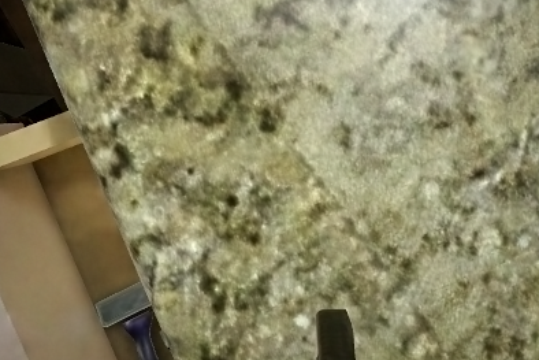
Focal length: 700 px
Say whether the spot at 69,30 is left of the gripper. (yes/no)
Yes.
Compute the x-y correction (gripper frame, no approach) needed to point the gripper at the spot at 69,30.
Left: 0.113 m and up: 0.074 m.
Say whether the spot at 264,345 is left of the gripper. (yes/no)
Yes.
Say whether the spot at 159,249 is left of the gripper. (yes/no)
Yes.
